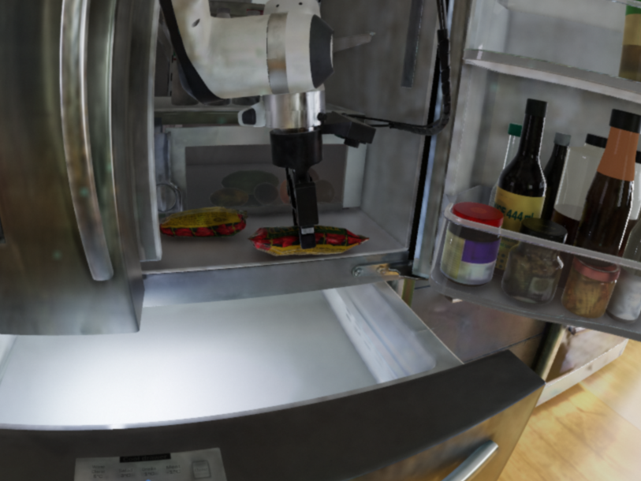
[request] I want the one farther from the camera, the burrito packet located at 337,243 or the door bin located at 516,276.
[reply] The burrito packet
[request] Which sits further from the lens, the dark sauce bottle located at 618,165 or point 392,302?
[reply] Point 392,302
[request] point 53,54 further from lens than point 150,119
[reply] Nope
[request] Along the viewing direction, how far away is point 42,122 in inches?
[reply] About 12.9 inches
